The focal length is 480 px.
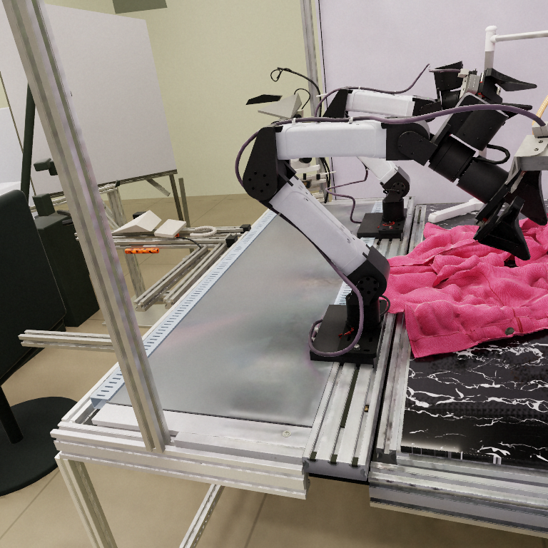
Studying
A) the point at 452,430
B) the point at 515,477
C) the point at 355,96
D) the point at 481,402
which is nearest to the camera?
the point at 515,477

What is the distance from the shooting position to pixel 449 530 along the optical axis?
4.509ft

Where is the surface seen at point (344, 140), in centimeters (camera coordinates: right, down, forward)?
(11.3, -21.4, 77.8)

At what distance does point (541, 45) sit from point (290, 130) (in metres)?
1.08

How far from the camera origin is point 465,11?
1444 mm

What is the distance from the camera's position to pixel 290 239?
59.19 inches

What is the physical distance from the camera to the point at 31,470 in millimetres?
1773

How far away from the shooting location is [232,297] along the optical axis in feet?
3.91

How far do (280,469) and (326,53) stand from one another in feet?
4.51

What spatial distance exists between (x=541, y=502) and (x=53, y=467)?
1703 millimetres

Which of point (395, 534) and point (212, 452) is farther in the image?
point (395, 534)

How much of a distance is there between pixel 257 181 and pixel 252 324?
35.2 centimetres

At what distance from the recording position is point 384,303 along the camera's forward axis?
1.00m

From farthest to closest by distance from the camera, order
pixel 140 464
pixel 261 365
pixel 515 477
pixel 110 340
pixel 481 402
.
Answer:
pixel 110 340
pixel 261 365
pixel 140 464
pixel 481 402
pixel 515 477

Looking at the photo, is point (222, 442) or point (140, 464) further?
point (140, 464)

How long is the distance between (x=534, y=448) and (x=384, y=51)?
4.300 feet

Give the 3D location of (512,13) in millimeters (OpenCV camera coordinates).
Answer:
(695, -758, 1412)

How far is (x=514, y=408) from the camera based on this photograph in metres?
0.72

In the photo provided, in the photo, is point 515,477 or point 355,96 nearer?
point 515,477

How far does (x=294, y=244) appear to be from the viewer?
1.46 m

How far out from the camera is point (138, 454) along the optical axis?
79.4 cm

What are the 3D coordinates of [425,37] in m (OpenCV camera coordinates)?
(0.471, -0.734, 1.505)

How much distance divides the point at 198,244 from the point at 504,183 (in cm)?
104.2
